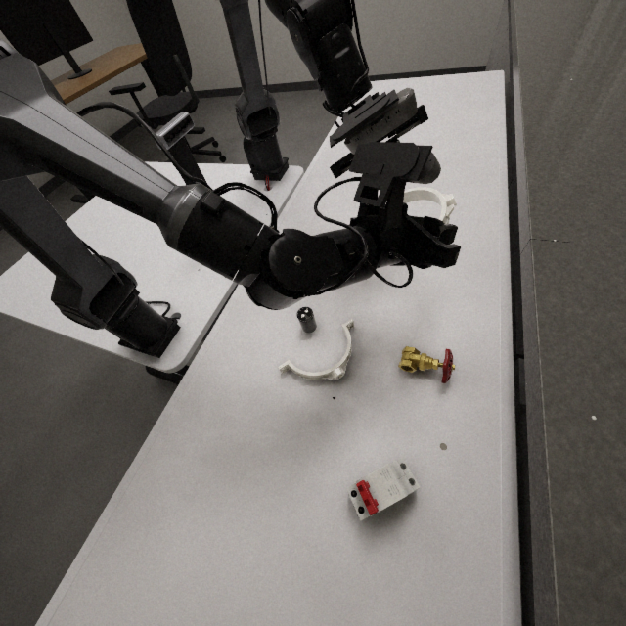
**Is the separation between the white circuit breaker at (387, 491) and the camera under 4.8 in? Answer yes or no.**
No.

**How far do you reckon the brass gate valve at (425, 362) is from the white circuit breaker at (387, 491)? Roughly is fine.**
About 7 in.

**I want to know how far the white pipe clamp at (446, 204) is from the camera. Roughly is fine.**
About 14 in.

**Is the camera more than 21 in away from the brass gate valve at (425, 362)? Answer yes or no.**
No.

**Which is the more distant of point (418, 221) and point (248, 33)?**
Point (248, 33).

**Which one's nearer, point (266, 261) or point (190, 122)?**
Point (266, 261).

